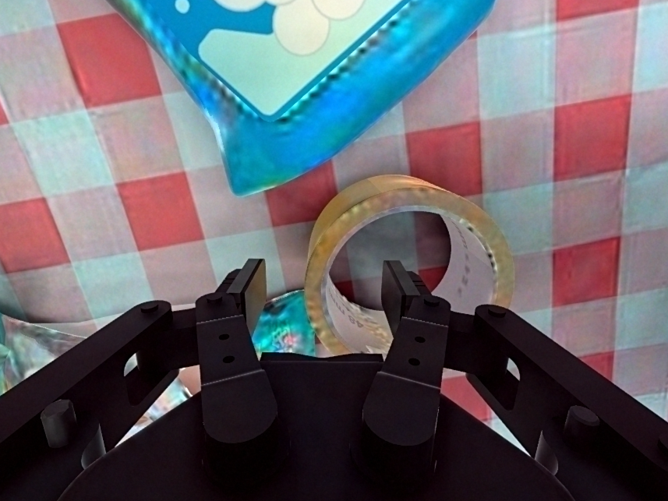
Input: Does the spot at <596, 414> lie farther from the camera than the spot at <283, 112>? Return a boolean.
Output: False
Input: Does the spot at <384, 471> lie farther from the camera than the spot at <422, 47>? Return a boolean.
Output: False
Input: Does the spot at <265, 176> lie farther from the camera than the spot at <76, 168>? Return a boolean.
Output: False
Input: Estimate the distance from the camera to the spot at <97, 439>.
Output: 71 mm.
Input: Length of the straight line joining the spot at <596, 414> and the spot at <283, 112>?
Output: 128 mm.
